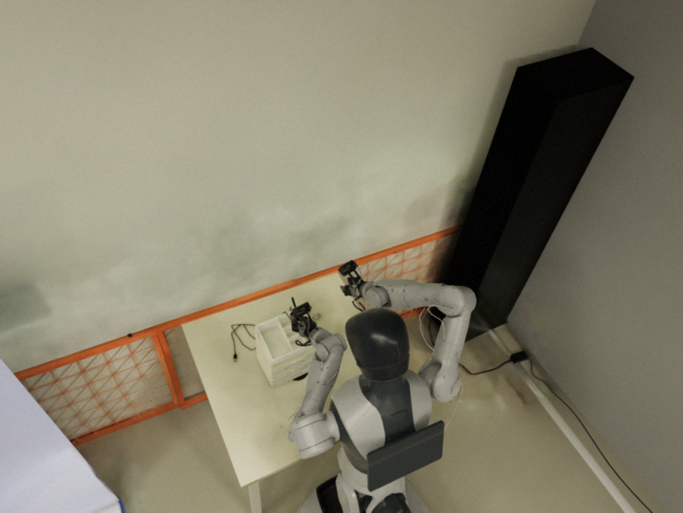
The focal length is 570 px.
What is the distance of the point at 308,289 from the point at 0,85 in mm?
1595

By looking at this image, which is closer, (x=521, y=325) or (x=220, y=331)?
(x=220, y=331)

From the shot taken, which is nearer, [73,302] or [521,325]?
[73,302]

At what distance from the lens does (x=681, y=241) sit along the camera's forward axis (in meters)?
2.376

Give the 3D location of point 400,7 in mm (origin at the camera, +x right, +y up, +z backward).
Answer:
(203, 846, -1939)

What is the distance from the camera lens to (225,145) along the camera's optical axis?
2027 millimetres

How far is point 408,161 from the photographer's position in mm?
2561

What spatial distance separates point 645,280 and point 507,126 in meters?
0.961

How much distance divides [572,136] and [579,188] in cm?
44.3

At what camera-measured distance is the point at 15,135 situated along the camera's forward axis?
1.656 meters

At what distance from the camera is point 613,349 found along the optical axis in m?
2.919

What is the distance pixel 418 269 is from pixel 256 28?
1.887 m

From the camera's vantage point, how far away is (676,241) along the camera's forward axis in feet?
7.861

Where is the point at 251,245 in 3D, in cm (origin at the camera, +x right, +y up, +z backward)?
(-39.5, 5.0, -248.7)

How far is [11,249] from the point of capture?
1939 millimetres

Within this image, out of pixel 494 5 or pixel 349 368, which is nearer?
pixel 494 5

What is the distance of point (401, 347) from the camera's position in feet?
5.360
